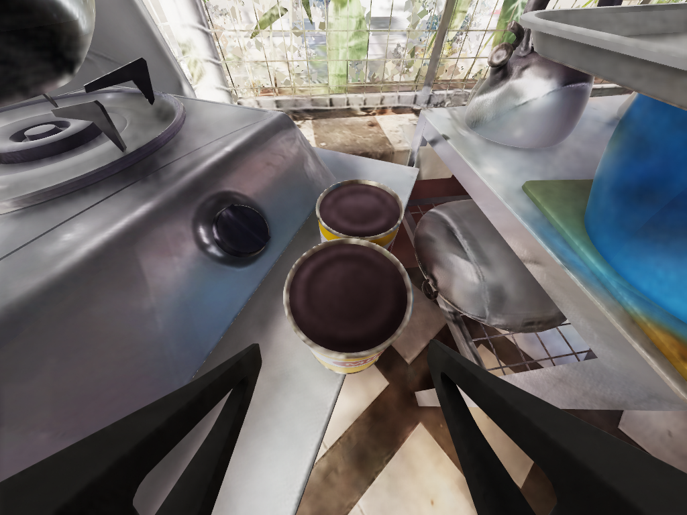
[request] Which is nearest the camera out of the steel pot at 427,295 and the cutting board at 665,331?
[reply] The cutting board.
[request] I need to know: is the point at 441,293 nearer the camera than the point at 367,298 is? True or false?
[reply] False.
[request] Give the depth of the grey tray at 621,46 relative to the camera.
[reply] 102 millimeters.
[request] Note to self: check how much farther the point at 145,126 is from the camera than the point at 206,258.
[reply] 52 millimeters.
